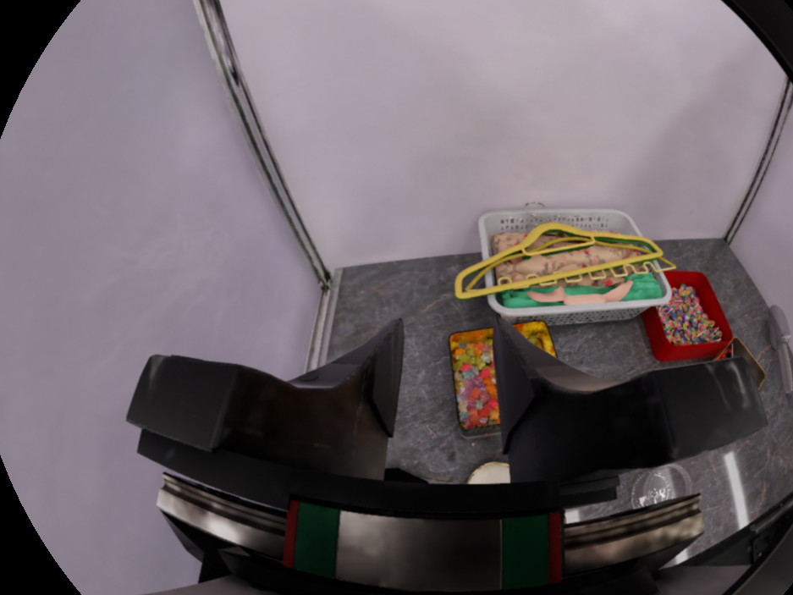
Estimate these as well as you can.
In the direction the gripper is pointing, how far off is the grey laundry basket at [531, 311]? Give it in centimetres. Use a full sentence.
Moving straight along its axis, the tool tip reaches the level of the grey laundry basket at [531, 311] after 19.4 cm.
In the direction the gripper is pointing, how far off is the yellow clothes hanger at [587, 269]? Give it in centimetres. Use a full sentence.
Moving straight along its axis, the tool tip reaches the level of the yellow clothes hanger at [587, 269] after 26.6 cm.
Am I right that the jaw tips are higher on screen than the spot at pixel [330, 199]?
No.
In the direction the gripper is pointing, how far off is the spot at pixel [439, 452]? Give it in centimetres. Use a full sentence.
Moving straight along its axis, the tool tip reaches the level of the spot at pixel [439, 452] after 0.9 cm.
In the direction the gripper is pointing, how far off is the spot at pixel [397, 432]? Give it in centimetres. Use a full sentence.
Moving straight along its axis, the tool tip reaches the level of the spot at pixel [397, 432] after 4.0 cm.
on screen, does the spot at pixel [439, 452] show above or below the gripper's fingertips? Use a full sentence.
In the camera image, the spot at pixel [439, 452] is below the gripper's fingertips.
